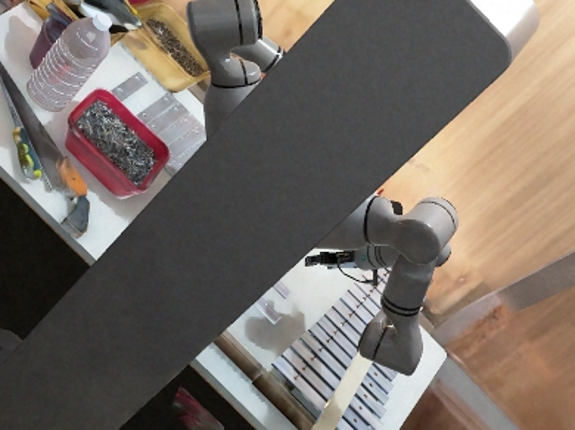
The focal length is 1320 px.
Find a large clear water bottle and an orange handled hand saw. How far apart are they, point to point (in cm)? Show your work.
Large clear water bottle: pixel (53, 87), depth ≈ 252.4 cm
Orange handled hand saw: pixel (52, 159), depth ≈ 250.0 cm
Offset in the image plane ≈ 14.1 cm
Depth offset = 252.4 - 250.0 = 2.4 cm
Distance = √(offset in the image plane² + depth offset²) = √(14.1² + 2.4²) = 14.3 cm
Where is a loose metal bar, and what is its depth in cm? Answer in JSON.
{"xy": [159, 105], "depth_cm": 280.5}
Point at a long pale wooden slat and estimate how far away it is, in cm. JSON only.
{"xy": [329, 423], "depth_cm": 250.0}
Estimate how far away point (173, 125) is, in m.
2.797
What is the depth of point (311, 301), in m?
2.760
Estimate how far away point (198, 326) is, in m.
2.098
